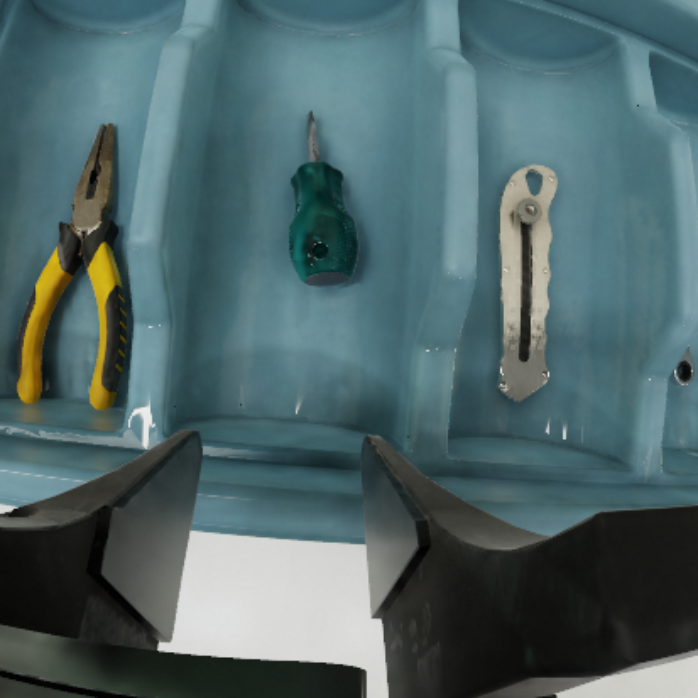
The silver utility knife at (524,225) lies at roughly 28 cm from the camera.
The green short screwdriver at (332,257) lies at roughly 24 cm from the camera.
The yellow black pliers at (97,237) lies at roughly 24 cm from the camera.
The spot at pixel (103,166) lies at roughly 25 cm from the camera.
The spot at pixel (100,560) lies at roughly 7 cm from the camera.
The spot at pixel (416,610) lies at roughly 9 cm from the camera.
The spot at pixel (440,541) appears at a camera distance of 8 cm.
